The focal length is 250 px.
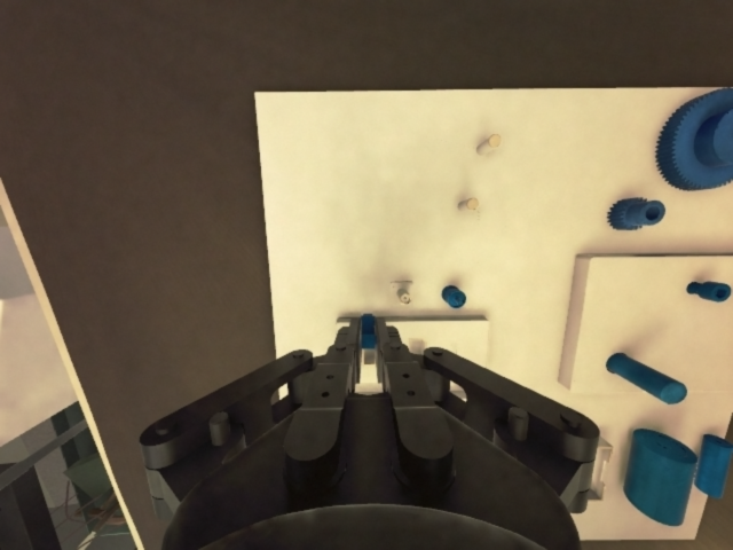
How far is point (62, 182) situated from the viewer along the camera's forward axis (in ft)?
0.60

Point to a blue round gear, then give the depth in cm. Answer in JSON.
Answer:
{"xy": [701, 124], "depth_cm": 16.0}

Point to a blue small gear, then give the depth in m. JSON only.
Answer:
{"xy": [648, 213], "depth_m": 0.167}

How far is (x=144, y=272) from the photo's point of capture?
194 millimetres

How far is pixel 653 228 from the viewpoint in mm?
182

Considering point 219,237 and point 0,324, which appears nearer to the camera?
point 219,237

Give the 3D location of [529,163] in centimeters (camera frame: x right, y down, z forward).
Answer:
(11.5, -7.8, 17.4)

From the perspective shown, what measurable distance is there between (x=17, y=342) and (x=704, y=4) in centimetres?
67.3

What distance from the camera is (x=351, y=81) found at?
0.559 feet

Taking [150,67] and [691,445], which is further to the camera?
[691,445]

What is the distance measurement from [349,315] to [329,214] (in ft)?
0.26

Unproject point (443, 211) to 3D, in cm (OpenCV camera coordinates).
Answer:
(5.6, -4.6, 18.0)

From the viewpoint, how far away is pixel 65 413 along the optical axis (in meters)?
1.05

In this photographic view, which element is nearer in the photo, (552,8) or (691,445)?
(552,8)

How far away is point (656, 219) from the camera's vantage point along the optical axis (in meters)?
0.16

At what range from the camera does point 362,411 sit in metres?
0.08

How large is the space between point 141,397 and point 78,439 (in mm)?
1478

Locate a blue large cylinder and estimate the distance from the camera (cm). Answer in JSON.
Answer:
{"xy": [655, 455], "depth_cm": 19.0}

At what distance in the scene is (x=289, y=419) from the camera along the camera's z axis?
0.07m

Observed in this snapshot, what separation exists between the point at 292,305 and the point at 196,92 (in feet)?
0.54
